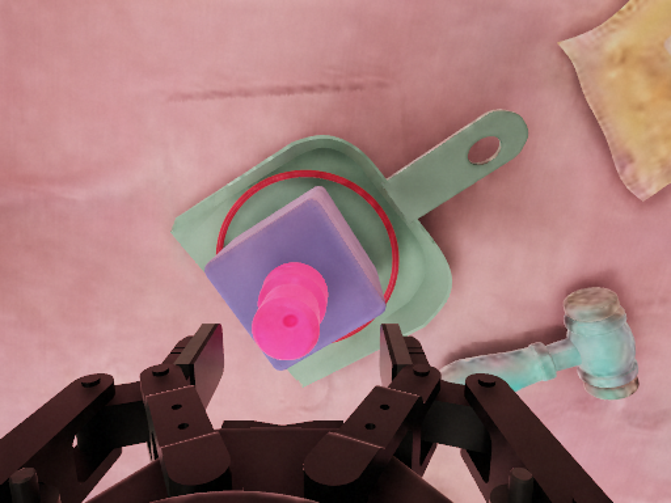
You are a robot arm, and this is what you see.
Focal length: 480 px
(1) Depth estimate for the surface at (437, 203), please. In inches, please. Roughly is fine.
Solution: About 11 inches
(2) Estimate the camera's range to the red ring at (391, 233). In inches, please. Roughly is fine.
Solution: About 12 inches
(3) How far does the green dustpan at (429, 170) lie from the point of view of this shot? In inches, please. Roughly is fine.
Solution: About 10 inches
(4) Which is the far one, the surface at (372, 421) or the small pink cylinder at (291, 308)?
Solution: The small pink cylinder at (291, 308)
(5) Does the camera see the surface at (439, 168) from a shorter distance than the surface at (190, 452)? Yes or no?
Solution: No
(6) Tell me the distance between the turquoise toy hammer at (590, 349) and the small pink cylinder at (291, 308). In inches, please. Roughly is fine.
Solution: About 8 inches
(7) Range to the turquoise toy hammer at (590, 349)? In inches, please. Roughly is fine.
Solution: About 12 inches
